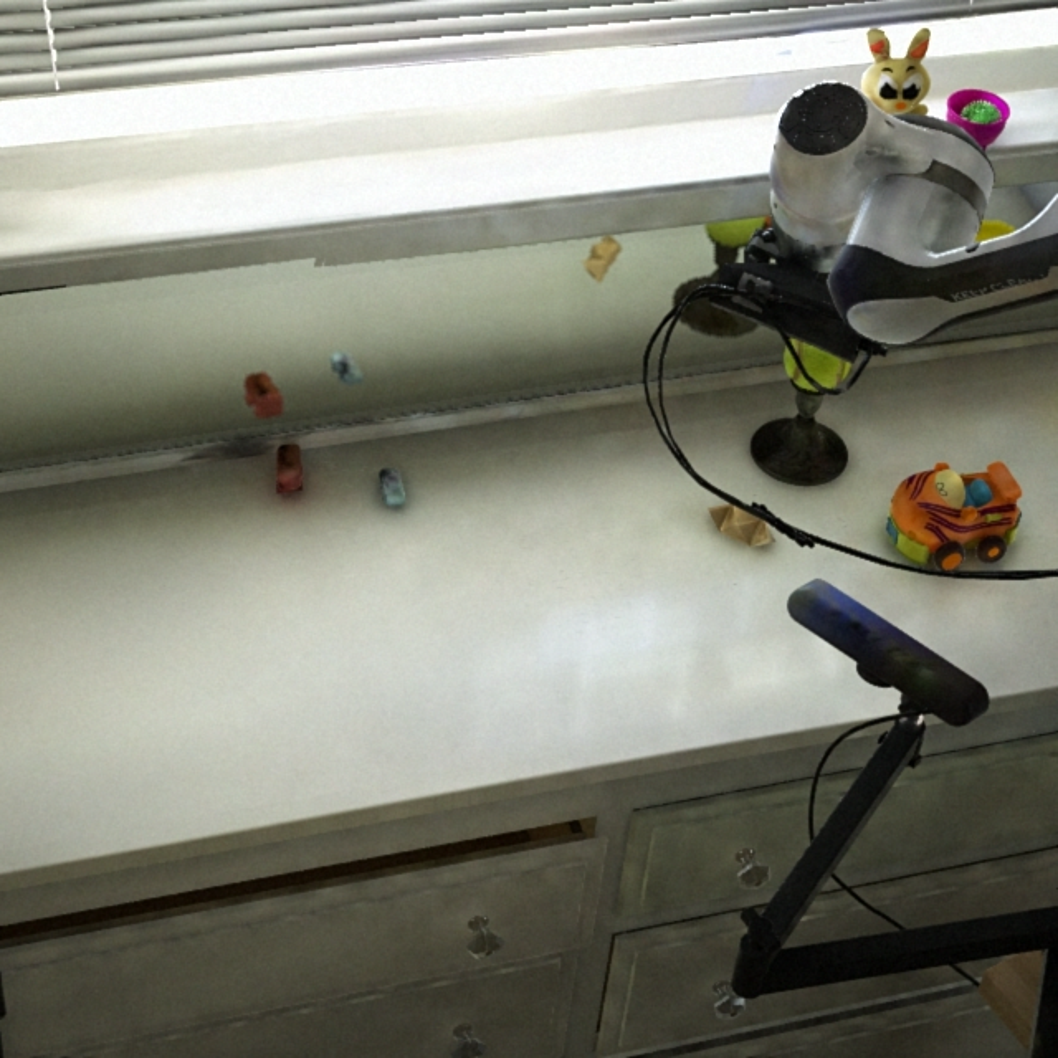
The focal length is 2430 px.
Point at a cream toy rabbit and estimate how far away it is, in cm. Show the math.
Location: (893, 96)
Opposite edges: (866, 70), (927, 71)
Size in the image = √((927 − 866)² + (71 − 70)²) = 61 px
Real size ≈ 5.4 cm
Depth = focal length × real size ÷ size in the image = 2430 × 5.4 ÷ 61 = 215.1 cm
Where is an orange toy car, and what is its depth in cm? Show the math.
Location: (934, 505)
Opposite edges: (887, 518), (1021, 514)
Size in the image = √((1021 − 887)² + (518 − 514)²) = 134 px
Real size ≈ 12.4 cm
Depth = focal length × real size ÷ size in the image = 2430 × 12.4 ÷ 134 = 224.9 cm
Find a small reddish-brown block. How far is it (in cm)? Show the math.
Location: (291, 485)
Opposite edges: (289, 445), (289, 492)
Size in the image = 492 − 445 = 47 px
Real size ≈ 4.4 cm
Depth = focal length × real size ÷ size in the image = 2430 × 4.4 ÷ 47 = 227.5 cm
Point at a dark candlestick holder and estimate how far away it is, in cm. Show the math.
Location: (822, 455)
Opposite edges: (775, 420), (845, 467)
Size in the image = √((845 − 775)² + (467 − 420)²) = 84 px
Real size ≈ 8.5 cm
Depth = focal length × real size ÷ size in the image = 2430 × 8.5 ÷ 84 = 245.9 cm
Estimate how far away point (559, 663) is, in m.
2.128
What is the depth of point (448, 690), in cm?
209.5
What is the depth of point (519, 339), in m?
2.302
